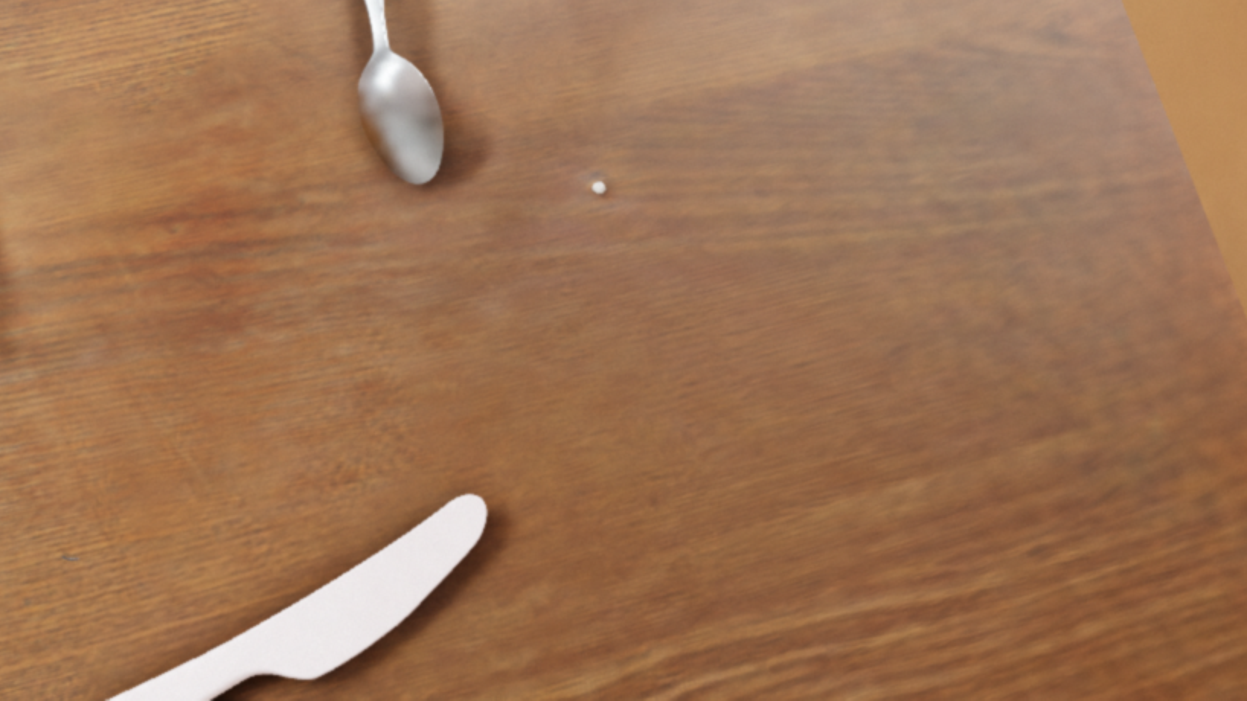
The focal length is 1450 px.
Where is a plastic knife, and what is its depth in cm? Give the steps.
Position in the image: (377, 585)
Edges: (297, 603), (334, 668)
Size in pixels = √((334 − 297)² + (668 − 603)²) = 75 px
Physical size ≈ 2.2 cm
Distance = focal length × physical size ÷ size in pixels = 1450 × 2.2 ÷ 75 = 42.5 cm
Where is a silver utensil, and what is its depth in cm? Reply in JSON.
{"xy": [407, 127], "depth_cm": 46.2}
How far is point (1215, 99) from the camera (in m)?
0.482
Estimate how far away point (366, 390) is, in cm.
45.3
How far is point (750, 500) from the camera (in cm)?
45.8
